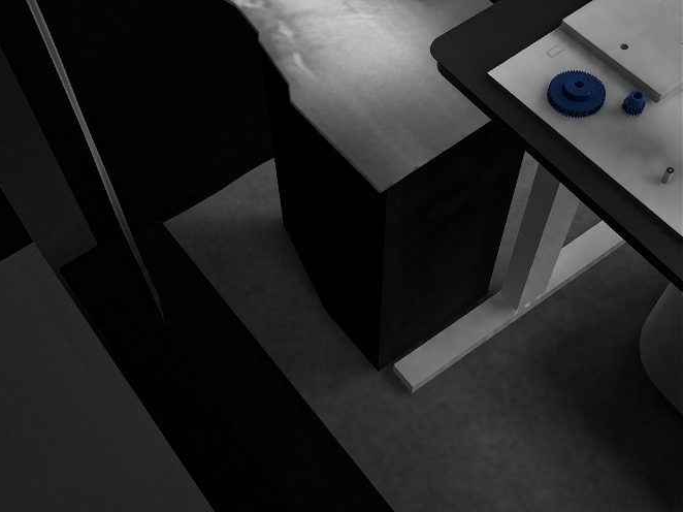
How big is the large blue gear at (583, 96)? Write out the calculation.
True size ~ 6.2 cm
Endpoints: (548, 84), (603, 103)
Apparent size = sqrt((603 - 548)**2 + (103 - 84)**2) = 58 px
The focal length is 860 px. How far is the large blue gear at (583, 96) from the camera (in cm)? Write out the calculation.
Depth = focal length * true size / apparent size = 860 * 6.2 / 58 = 91.9 cm
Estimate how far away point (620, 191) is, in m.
0.908
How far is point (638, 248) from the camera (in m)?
0.895
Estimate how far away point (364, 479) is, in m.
1.655
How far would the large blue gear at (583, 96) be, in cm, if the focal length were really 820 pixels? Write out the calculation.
Depth = focal length * true size / apparent size = 820 * 6.2 / 58 = 87.7 cm
